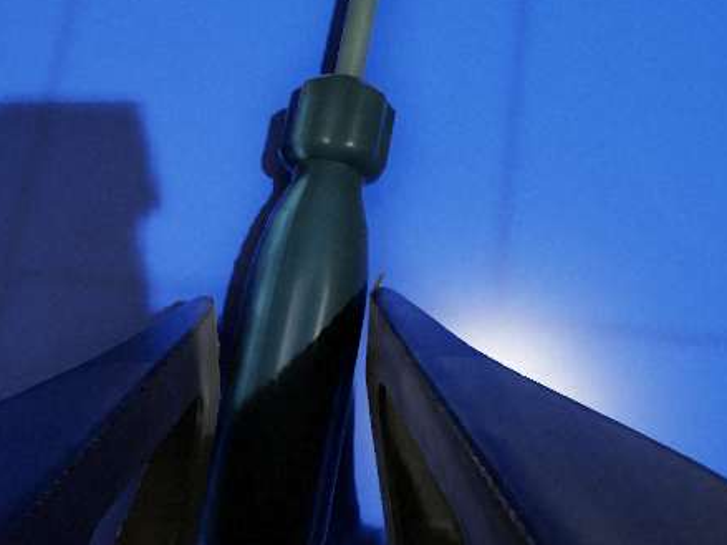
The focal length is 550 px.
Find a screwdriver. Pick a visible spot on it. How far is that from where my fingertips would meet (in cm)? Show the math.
Where the fingertips would meet: pixel (293, 319), depth ~ 10.0 cm
Screwdriver: pixel (275, 509), depth ~ 8.7 cm
Forward = object depth - fingertip depth = 8.7 - 10.0 = -1.3 cm
Right of the fingertips ~ -0.2 cm
Down from the fingertips ~ 2.9 cm
Straight-line distance = sqrt(forward**2 + right**2 + down**2) = sqrt((-1.3)**2 + (-0.2)**2 + 2.9**2) = 3.2 cm
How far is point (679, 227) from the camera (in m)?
0.12
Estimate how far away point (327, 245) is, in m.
0.10
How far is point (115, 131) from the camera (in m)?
0.12
